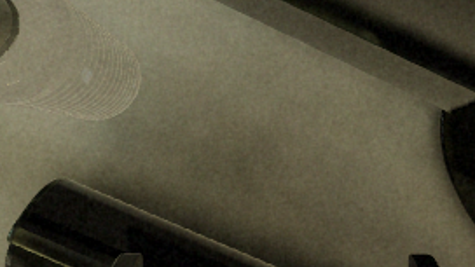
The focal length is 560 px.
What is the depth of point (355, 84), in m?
0.409
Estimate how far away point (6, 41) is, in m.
0.232
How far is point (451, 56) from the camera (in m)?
0.271
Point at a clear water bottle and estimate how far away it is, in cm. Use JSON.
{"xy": [75, 60], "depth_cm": 26.5}
